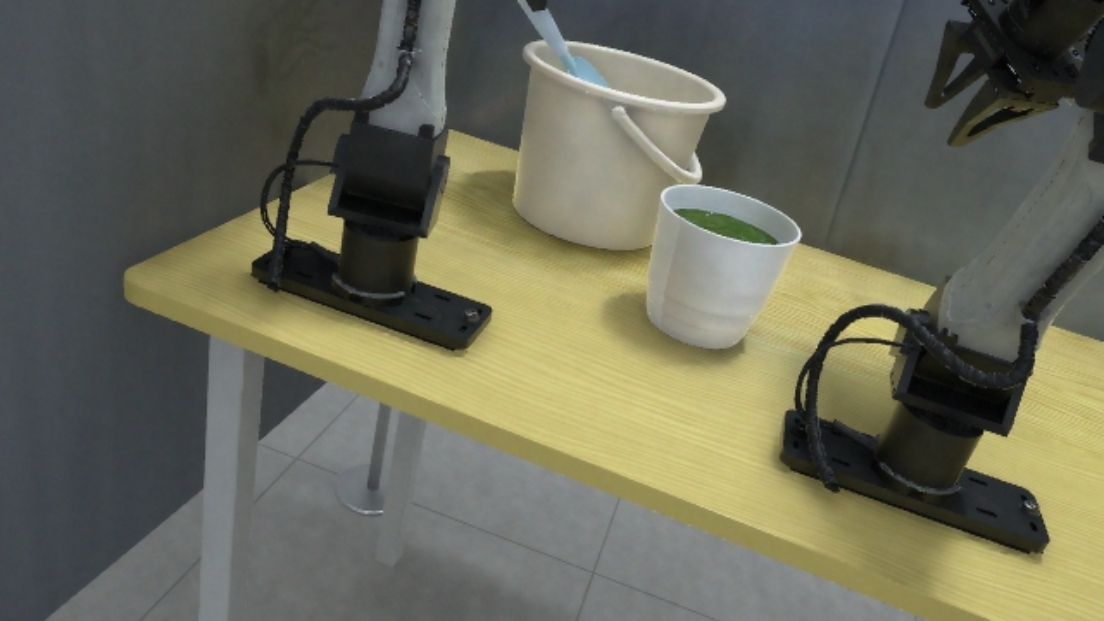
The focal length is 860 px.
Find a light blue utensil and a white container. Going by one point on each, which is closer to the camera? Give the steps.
Light blue utensil: pixel (578, 71), depth ≈ 98.4 cm
White container: pixel (697, 242), depth ≈ 74.3 cm
Depths: 74.3 < 98.4
Closer: white container
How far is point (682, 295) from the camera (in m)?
0.774
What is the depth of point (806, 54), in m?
1.036
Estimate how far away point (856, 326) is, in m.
0.922
